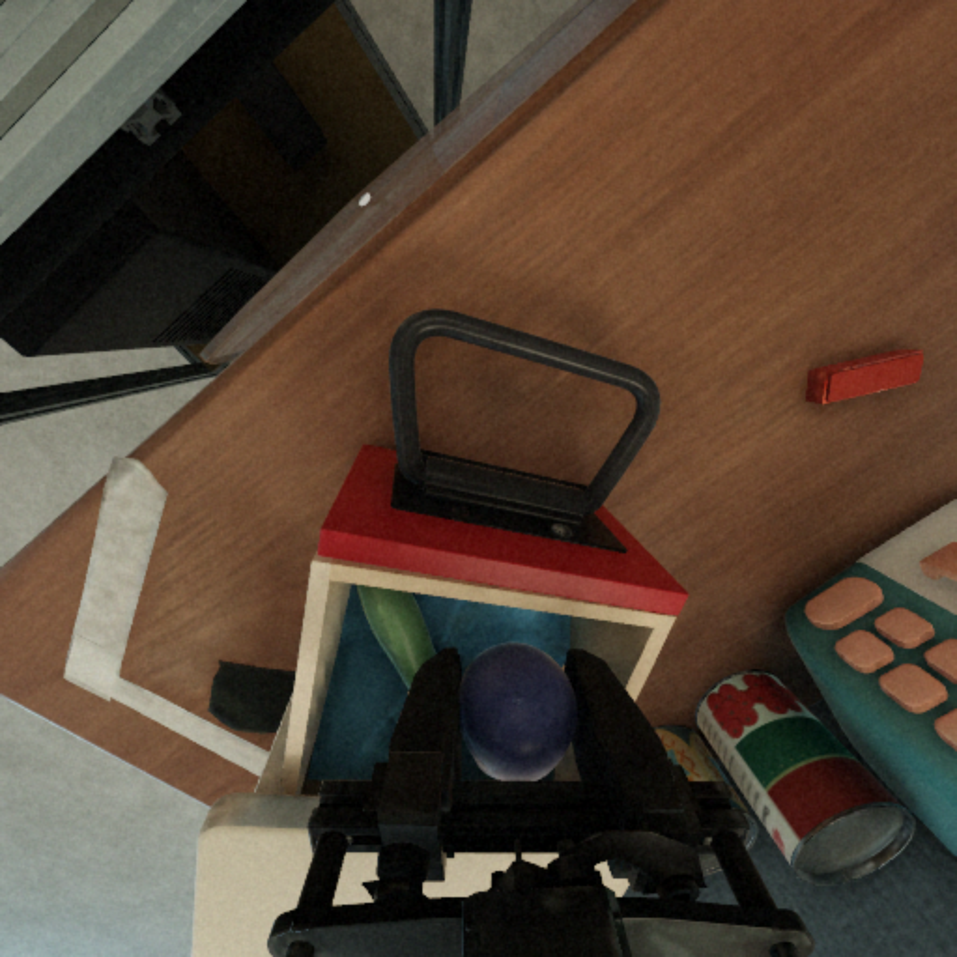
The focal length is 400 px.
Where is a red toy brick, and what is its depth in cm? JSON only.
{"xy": [845, 374], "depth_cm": 18.5}
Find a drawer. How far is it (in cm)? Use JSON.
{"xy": [531, 554], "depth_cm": 12.5}
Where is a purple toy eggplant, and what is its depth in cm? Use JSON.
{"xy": [501, 686], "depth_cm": 10.8}
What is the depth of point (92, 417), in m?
0.787
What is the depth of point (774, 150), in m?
0.160
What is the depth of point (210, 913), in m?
0.129
